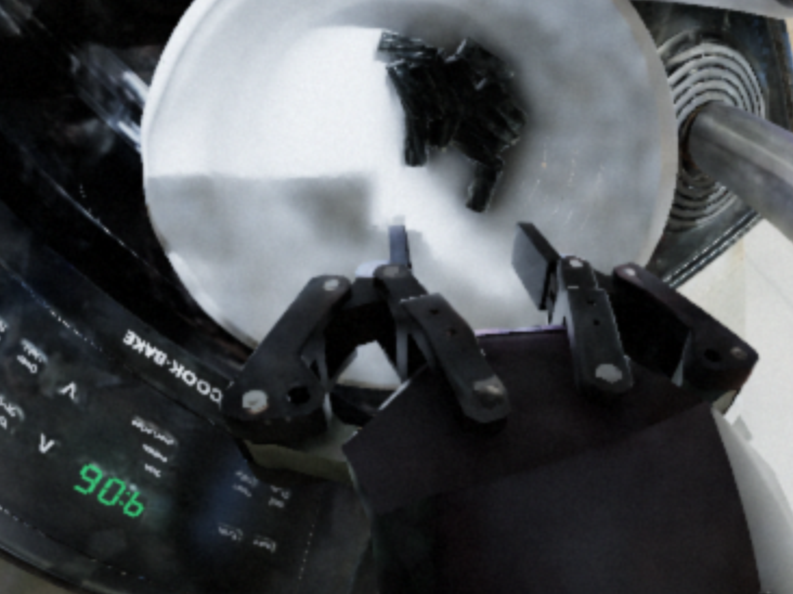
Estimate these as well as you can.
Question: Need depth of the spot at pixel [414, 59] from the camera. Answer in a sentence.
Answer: Along the camera's viewing axis, the spot at pixel [414, 59] is 238 mm out.

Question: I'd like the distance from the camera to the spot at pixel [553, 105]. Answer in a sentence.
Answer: The spot at pixel [553, 105] is at a depth of 236 mm.

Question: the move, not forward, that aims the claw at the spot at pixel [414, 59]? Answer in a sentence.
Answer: The planar move that aligns the end effector with the spot at pixel [414, 59] is 9 mm to the left and 79 mm up.

